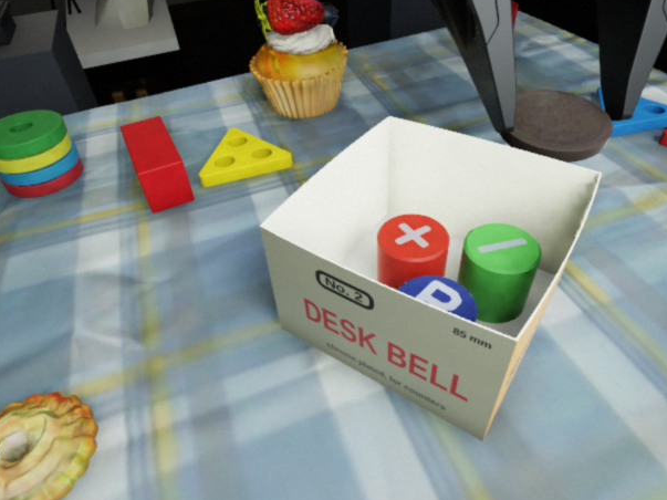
What is the direct line distance between the strawberry cupcake @ column 309, row 74 and pixel column 128, row 291 (centimeters)?
around 17.0 cm
Check whether the distance from the camera to the strawberry cupcake @ column 309, row 74 is below 38 cm.
yes
Which is the more faraway one, the green cylinder @ column 500, row 287 or the red block @ column 162, row 195?
the red block
Would pixel column 28, row 170 be farther from the viewpoint than pixel column 285, row 306?
yes
How much more distant than pixel column 128, row 291 is the yellow triangle @ column 257, row 160 (centimeters)?
around 5.8 cm
Please tell me whether pixel column 471, row 398 or pixel column 464, row 278 is farther from the camera.
pixel column 464, row 278
How far is pixel column 7, row 134 from where the picture was taken (centimeters)?
around 26.4 cm
